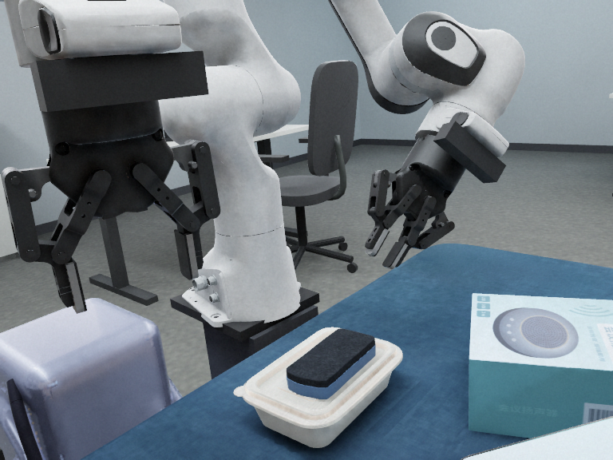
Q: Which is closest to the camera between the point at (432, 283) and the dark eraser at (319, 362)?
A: Looks like the dark eraser at (319, 362).
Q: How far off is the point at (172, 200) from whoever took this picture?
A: The depth is 38.2 cm.
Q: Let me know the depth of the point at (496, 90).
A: 68.4 cm from the camera.
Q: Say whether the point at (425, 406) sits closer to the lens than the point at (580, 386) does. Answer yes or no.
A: no
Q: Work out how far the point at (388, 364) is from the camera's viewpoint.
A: Roughly 61.8 cm.
